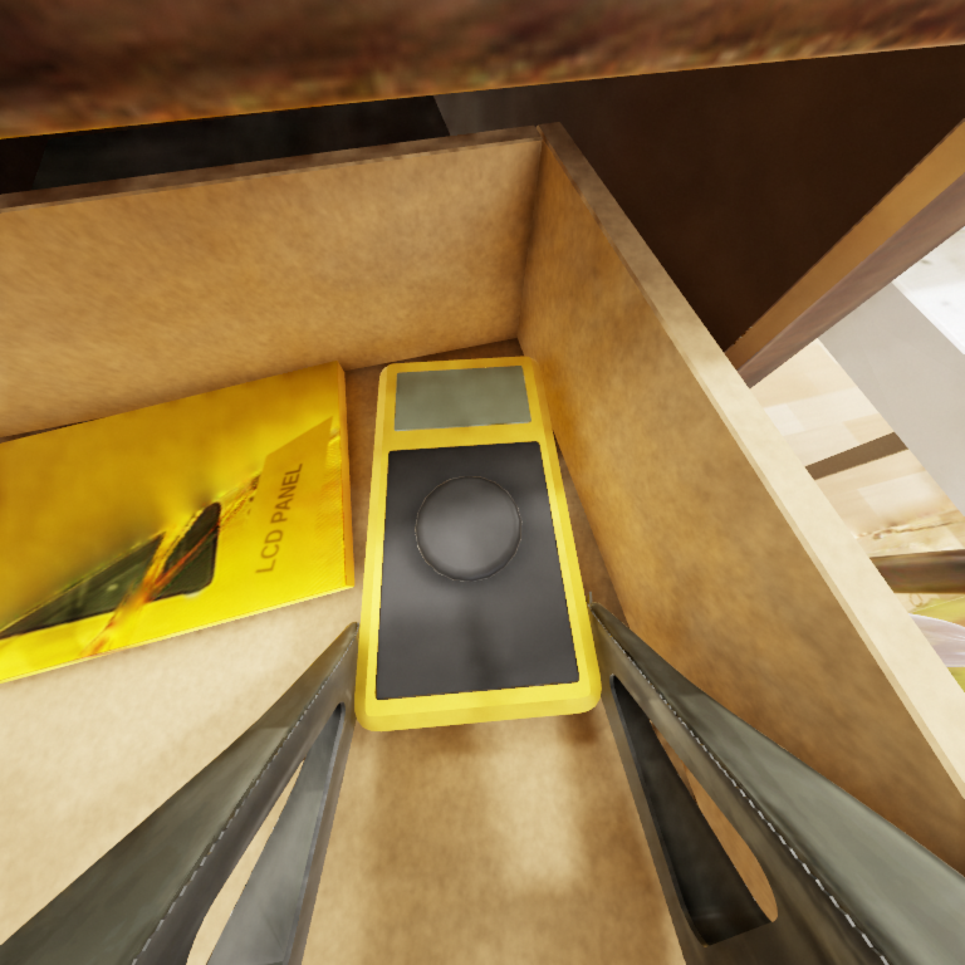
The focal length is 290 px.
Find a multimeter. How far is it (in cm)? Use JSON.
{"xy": [426, 655], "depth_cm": 8.0}
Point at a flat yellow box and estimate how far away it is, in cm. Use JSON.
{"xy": [216, 463], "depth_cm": 13.0}
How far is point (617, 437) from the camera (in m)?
0.09
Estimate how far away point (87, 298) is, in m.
0.10
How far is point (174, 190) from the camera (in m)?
0.08
